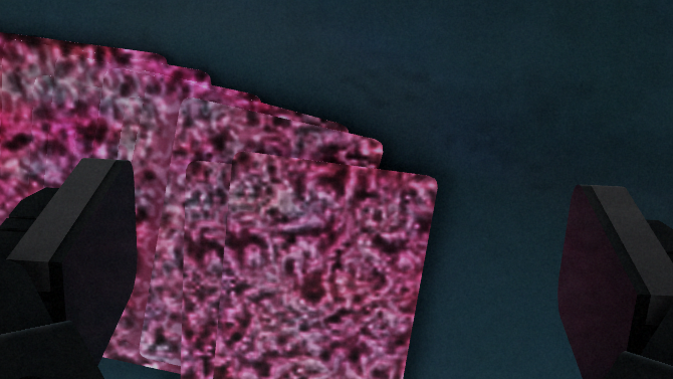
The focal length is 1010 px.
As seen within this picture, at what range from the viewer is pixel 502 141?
0.921 feet

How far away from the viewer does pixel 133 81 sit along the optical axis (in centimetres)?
27.4

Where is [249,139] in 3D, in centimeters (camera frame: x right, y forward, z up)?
(-2.4, 27.8, 1.4)

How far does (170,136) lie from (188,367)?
0.07 m

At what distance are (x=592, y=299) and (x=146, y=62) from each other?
16.8cm

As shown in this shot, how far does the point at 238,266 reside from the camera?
289 millimetres

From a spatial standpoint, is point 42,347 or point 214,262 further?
point 214,262

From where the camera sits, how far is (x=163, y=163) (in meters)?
0.28

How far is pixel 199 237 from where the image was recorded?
28.8 centimetres

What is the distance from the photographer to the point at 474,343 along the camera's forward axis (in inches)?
12.07

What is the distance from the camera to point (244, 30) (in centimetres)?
27.2

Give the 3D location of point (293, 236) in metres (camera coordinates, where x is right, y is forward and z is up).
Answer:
(-0.012, 0.284, -0.013)

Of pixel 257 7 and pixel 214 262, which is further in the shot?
pixel 214 262

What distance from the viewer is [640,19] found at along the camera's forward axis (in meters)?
0.27

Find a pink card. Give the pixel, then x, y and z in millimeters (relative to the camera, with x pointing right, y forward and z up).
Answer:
[305,353], at (-9, 299, -49)

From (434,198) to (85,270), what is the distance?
161mm

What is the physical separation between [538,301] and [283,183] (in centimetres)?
8.6

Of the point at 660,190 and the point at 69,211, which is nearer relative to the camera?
the point at 69,211
